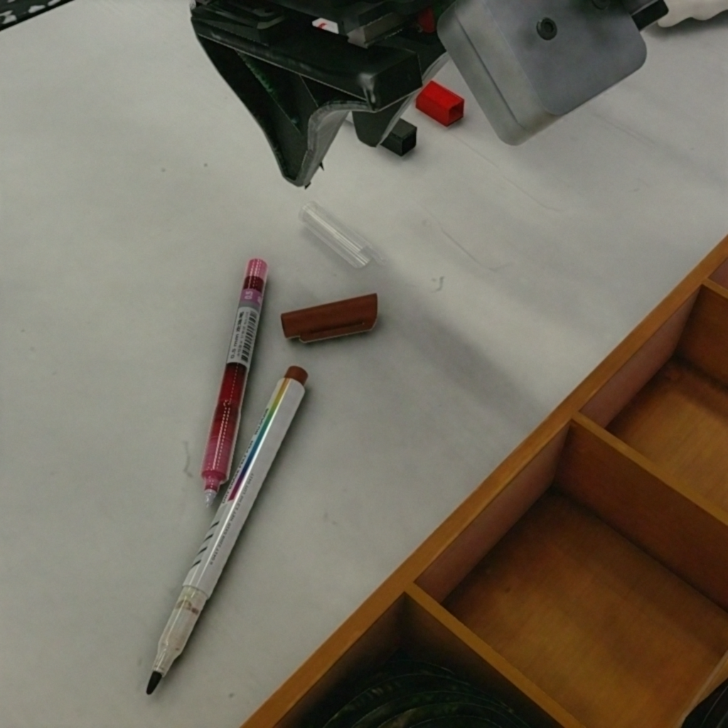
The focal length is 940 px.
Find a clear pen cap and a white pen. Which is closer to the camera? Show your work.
Clear pen cap: at (312, 219), depth: about 43.0 cm
White pen: at (263, 452), depth: about 35.2 cm
Comparison: 35.2 < 43.0
Closer to the camera: white pen
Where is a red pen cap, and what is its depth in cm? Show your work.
Location: (428, 99)
Edge pixels: (432, 118), (449, 90)
Size in pixels = sqrt((449 - 432)^2 + (118 - 90)^2) = 33 px
Real size: about 1.6 cm
Distance from the camera = focal length * real size / size in pixels = 940 * 1.6 / 33 = 45.6 cm
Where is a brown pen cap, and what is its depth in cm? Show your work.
Location: (314, 320)
Edge pixels: (283, 331), (377, 310)
Size in pixels = sqrt((377 - 283)^2 + (331 - 310)^2) = 96 px
Real size: about 4.0 cm
Distance from the camera = focal length * real size / size in pixels = 940 * 4.0 / 96 = 39.2 cm
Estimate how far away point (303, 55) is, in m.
0.30
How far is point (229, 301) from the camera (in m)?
0.41
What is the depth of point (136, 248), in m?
0.43
